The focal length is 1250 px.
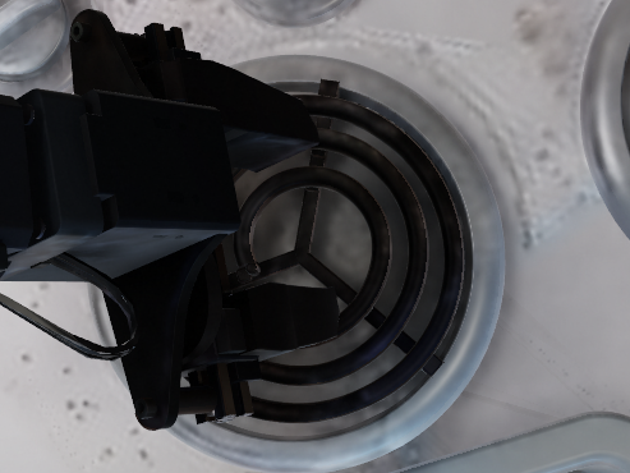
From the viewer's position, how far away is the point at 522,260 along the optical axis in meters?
0.401

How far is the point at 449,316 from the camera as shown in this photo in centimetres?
38.2

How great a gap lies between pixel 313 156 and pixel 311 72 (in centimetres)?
2.7

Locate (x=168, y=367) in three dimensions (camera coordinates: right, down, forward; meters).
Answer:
(-0.033, 0.030, 0.281)

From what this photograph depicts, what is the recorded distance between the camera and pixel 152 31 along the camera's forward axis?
0.314m

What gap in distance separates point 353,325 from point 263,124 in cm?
8.7

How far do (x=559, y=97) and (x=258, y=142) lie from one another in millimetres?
125

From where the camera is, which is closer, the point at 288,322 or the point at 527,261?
the point at 288,322

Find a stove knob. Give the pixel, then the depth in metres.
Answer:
[9,14], 0.403 metres

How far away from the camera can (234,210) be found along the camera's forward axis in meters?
0.271

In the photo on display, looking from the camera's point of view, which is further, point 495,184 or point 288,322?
point 495,184

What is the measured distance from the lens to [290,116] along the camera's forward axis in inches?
13.06

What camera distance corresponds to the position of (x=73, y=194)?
9.53 inches

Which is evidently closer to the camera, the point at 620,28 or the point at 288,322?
the point at 288,322

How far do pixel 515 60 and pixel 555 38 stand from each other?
0.58 inches

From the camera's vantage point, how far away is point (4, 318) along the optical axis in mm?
410

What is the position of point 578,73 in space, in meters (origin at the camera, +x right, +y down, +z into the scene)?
(0.085, -0.053, 0.408)

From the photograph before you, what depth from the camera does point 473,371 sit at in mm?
389
